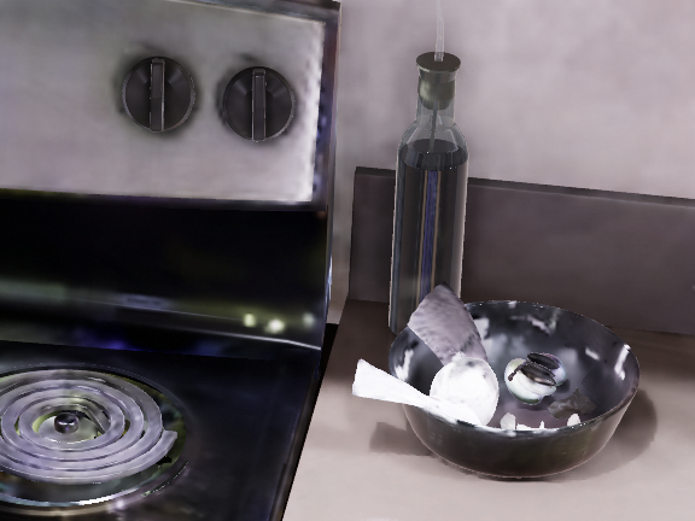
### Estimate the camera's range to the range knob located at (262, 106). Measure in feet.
Depth: 7.1 ft.

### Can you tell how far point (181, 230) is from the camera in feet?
That's 7.4 ft.

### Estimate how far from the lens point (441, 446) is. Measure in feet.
It's 7.0 ft away.

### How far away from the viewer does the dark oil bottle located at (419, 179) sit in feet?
Close to 7.3 ft.

